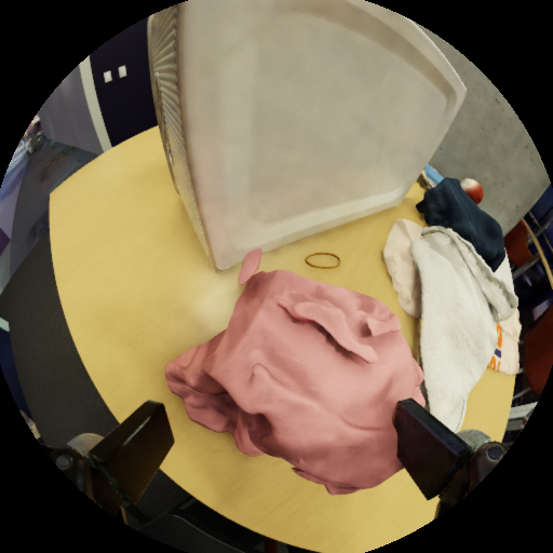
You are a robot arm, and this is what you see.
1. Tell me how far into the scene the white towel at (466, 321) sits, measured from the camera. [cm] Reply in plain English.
In camera coordinates, the white towel at (466, 321) has a depth of 15.9cm.
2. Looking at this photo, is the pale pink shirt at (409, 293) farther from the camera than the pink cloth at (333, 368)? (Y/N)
Y
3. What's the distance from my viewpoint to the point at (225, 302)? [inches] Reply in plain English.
From the viewpoint of this photo, the point at (225, 302) is 7.9in away.
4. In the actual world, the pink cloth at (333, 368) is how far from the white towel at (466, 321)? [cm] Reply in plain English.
From the pink cloth at (333, 368) to the white towel at (466, 321) it is 22.8cm.
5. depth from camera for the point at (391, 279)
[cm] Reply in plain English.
In this image, the depth of the point at (391, 279) is roughly 23.8cm.
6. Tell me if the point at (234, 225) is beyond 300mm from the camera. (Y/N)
N
